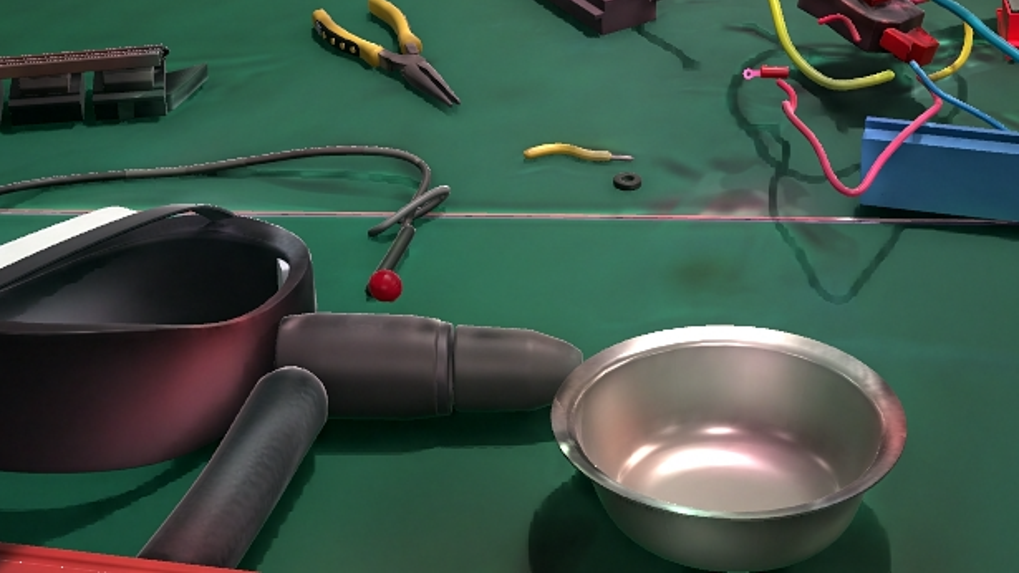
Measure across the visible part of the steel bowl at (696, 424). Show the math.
Real size ≈ 15.1 cm
Opposite edges: (560, 449), (902, 449)
Size in pixels = 902 − 560 = 342 px
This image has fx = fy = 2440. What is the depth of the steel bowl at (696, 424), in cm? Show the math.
Distance = focal length × real size ÷ size in pixels = 2440 × 15.1 ÷ 342 = 107.7 cm
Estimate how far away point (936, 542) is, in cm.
110.9
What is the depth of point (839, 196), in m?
1.392
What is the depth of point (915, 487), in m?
1.146
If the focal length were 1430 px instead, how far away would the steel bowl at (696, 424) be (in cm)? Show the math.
Distance = focal length × real size ÷ size in pixels = 1430 × 15.1 ÷ 342 = 63.1 cm
